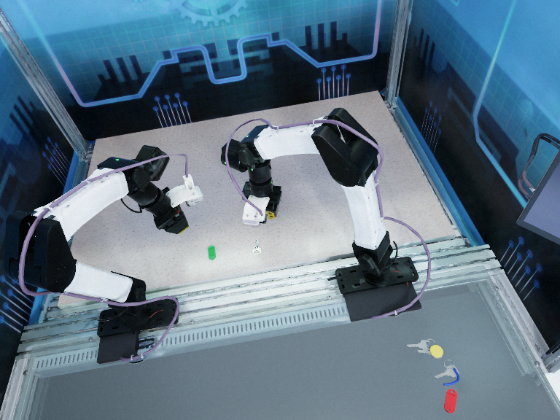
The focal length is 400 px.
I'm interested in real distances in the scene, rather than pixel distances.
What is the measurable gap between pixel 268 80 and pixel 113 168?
0.807 meters

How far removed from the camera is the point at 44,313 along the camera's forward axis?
1.113m

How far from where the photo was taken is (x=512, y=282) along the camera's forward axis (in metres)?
0.980

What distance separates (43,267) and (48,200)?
72.0 centimetres

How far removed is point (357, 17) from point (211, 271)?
944mm

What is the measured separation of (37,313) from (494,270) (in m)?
1.226

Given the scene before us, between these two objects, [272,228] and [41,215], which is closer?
[41,215]

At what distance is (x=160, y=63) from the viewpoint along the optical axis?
1.337 metres

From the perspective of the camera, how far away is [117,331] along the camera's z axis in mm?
978

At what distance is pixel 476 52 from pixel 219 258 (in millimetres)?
841

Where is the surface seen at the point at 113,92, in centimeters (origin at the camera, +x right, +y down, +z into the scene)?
(-58.1, -40.8, 138.9)

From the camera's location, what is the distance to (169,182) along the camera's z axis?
1329mm

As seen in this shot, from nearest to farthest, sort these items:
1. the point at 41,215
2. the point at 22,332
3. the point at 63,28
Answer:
the point at 41,215 < the point at 22,332 < the point at 63,28

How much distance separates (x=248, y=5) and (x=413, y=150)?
2.367ft

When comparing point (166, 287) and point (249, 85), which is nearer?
point (166, 287)

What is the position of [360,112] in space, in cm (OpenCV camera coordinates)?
(29.6, -35.8, 146.5)

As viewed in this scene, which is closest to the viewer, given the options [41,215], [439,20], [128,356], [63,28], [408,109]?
[41,215]

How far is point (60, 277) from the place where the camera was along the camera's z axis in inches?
26.50

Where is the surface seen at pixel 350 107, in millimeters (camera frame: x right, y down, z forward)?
(263, -383, 1490)

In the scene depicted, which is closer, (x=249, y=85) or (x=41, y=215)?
(x=41, y=215)

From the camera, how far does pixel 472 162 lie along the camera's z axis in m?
1.069

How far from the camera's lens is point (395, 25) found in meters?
1.339

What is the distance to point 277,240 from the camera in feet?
3.724
